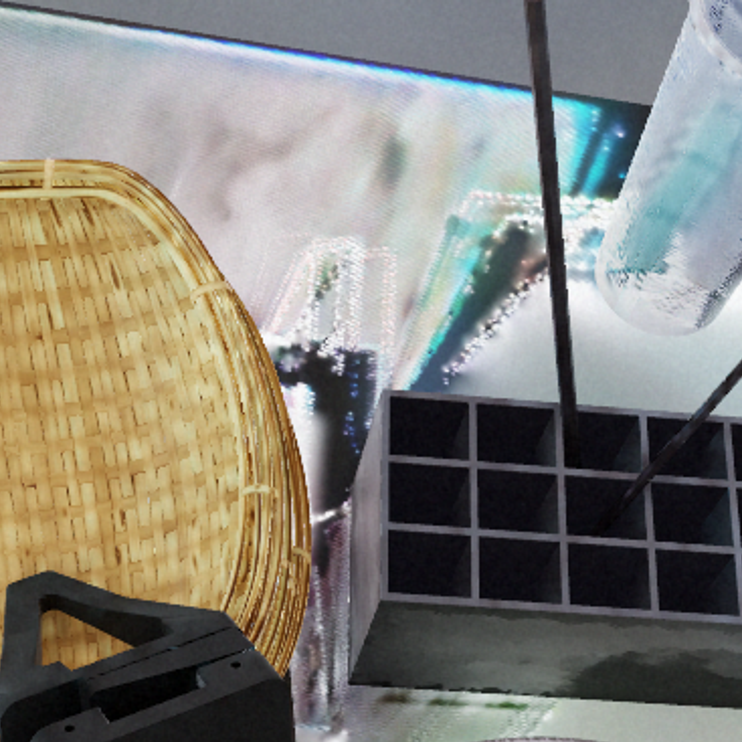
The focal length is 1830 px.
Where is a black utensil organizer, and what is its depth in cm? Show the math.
Position in the image: (696, 627)
Endpoints: (584, 699), (602, 406)
Span in the image = sqrt((602 - 584)^2 + (699 - 406)^2) = 294 px
Actual span: about 12.6 cm
Distance from the camera = focal length * actual span / span in the image = 1830 * 12.6 / 294 = 78.4 cm
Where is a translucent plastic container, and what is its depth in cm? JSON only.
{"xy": [672, 233], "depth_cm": 80.5}
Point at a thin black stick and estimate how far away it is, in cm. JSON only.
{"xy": [712, 403], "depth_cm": 69.5}
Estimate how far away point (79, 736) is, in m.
0.44
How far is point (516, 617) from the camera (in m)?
0.71
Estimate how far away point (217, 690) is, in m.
0.46
